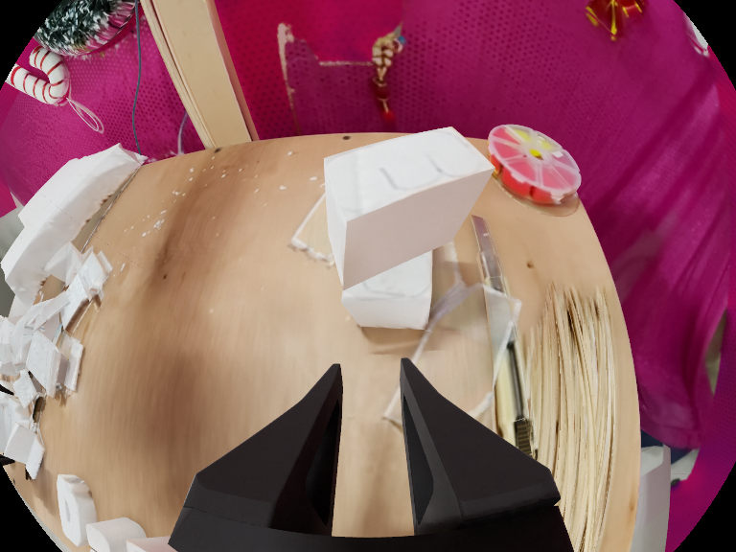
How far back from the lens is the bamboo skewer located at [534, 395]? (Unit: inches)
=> 6.1 inches
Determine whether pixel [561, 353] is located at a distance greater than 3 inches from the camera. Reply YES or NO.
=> YES
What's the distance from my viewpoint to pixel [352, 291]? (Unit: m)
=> 0.144 meters
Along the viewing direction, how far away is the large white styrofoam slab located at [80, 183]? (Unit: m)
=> 0.208 meters
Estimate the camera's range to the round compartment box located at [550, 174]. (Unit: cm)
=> 22.1 centimeters
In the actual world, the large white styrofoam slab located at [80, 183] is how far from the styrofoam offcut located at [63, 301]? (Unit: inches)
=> 5.8 inches
